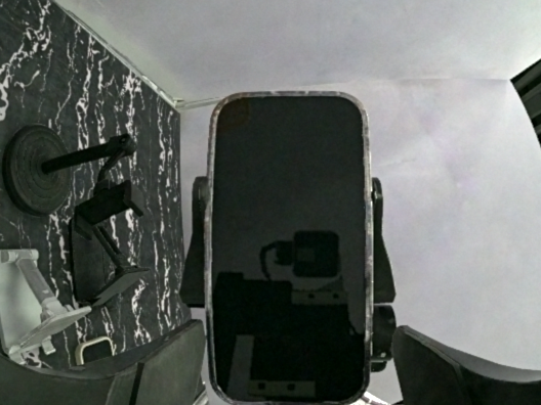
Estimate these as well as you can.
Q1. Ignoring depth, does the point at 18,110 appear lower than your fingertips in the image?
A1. no

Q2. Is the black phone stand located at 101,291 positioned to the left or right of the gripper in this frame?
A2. left

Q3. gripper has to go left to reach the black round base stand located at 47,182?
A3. yes

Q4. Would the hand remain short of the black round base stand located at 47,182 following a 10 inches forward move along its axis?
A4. no

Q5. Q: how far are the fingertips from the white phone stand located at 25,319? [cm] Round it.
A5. 33 centimetres

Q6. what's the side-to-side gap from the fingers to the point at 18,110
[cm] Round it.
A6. left by 33 centimetres

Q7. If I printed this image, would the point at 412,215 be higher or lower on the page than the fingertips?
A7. higher

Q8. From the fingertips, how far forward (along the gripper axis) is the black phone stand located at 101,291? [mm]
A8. 149 millimetres

